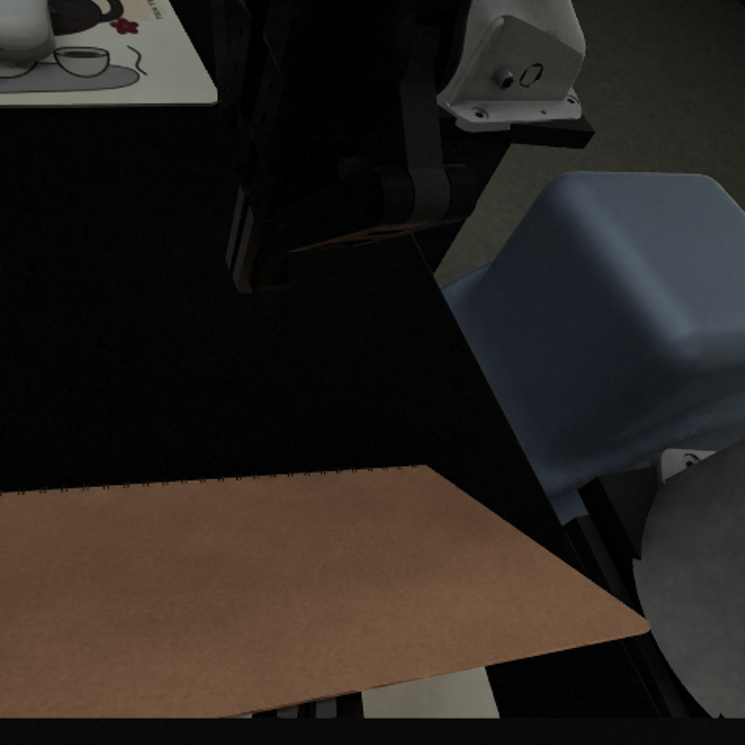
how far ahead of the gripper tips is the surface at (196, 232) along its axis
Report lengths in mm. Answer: 218 mm from the fingertips.
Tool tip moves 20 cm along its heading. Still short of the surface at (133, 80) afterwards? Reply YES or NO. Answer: YES.
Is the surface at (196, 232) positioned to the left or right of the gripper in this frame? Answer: Left!
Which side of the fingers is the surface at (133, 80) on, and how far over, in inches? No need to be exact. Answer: Around 6 in to the left.
